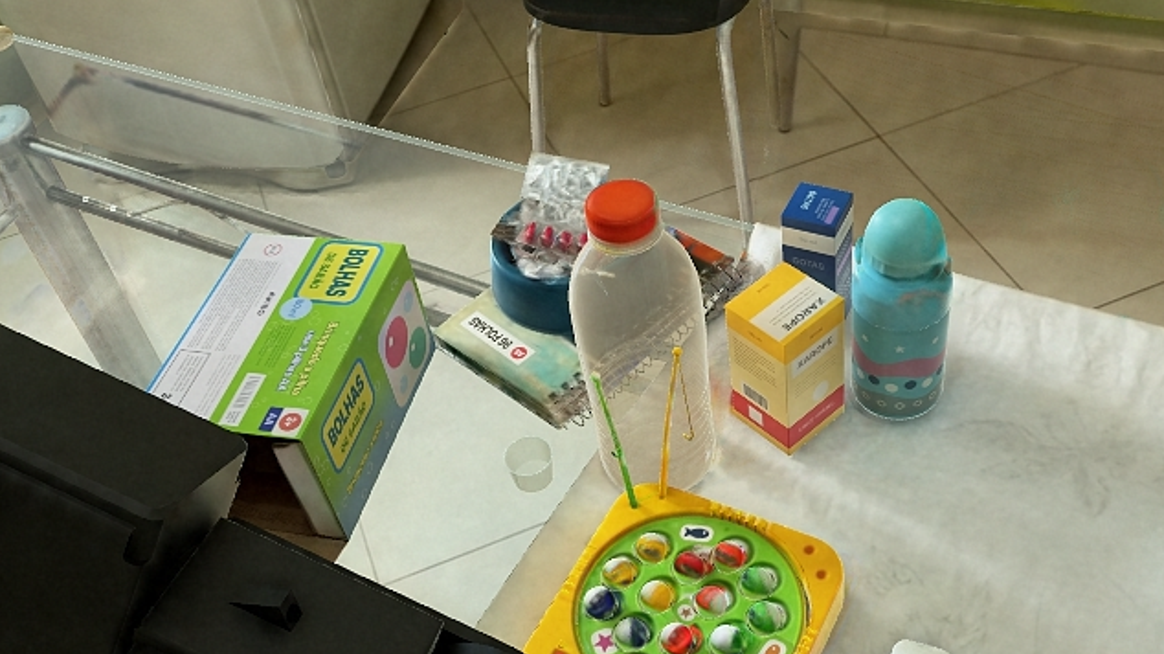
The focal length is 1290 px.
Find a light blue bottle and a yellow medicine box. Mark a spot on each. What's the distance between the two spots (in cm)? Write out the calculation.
Light blue bottle: at (896, 377), depth ≈ 87.4 cm
Yellow medicine box: at (808, 333), depth ≈ 83.0 cm
Offset in the image plane ≈ 7.3 cm
Depth offset = 87.4 - 83.0 = 4.4 cm
Straight-line distance = √(offset in the image plane² + depth offset²) = √(7.3² + 4.4²) = 8.5 cm
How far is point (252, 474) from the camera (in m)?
0.945
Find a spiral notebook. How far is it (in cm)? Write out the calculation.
Position in the image: (559, 395)
Opposite edges: (501, 391), (540, 332)
Size in the image = √((540 - 501)² + (391 - 332)²) = 71 px
Actual size ≈ 5.4 cm
Depth = focal length × actual size / size in the image = 1290 × 5.4 / 71 = 98.1 cm
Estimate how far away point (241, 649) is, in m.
0.480
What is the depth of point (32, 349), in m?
0.527
